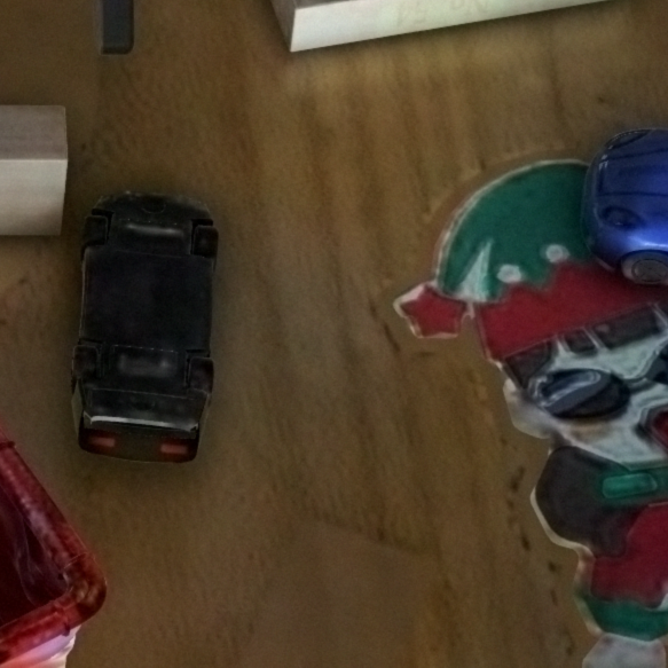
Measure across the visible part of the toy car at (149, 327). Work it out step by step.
Physical size ≈ 2.6 cm
Edge pixels: (80, 322), (210, 332)
Size in pixels = √((210 − 80)² + (332 − 322)²) = 130 px
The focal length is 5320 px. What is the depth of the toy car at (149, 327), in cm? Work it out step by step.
Distance from the camera = focal length × physical size / size in pixels = 5320 × 2.6 / 130 = 106.4 cm
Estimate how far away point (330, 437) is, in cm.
104.8
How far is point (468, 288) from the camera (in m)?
1.073
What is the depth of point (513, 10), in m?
1.117
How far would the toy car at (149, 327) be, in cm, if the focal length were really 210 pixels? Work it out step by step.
Distance from the camera = focal length × physical size / size in pixels = 210 × 2.6 / 130 = 4.2 cm
